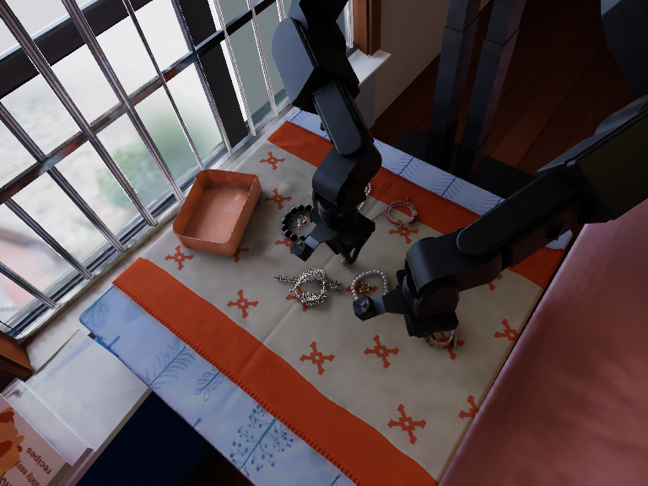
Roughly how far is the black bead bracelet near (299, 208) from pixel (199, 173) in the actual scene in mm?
235 millimetres
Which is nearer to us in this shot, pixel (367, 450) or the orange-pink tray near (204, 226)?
Pixel (367, 450)
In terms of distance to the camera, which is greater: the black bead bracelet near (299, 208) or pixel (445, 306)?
The black bead bracelet near (299, 208)
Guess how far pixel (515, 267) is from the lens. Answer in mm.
842 millimetres
